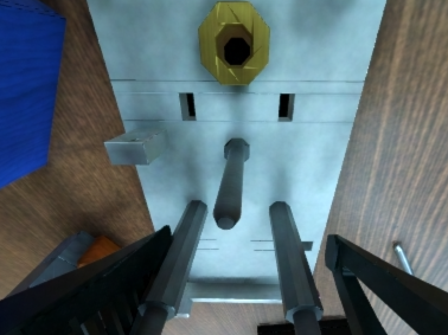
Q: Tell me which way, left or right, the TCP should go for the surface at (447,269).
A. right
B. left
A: A
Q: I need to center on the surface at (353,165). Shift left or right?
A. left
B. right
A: B
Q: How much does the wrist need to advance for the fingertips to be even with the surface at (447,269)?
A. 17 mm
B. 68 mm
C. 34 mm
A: B
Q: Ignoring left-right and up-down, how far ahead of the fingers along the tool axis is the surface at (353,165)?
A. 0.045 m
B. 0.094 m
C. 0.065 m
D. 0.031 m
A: A
